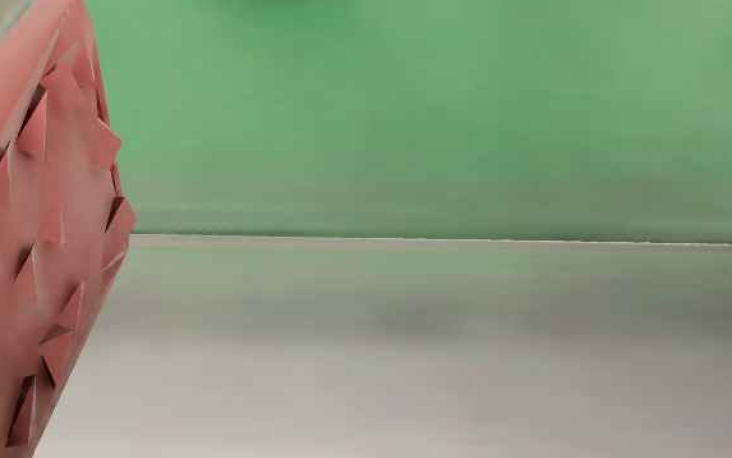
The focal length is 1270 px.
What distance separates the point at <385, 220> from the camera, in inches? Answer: Maybe 8.1 inches.
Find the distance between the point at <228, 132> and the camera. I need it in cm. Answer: Estimated at 21.0 centimetres.
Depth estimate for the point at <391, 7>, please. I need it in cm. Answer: 21.1 centimetres.
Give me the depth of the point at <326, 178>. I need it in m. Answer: Looks like 0.207 metres.
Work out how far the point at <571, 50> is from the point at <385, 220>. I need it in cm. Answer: It comes to 4.2 centimetres.
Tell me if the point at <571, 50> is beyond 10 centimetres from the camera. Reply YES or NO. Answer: YES
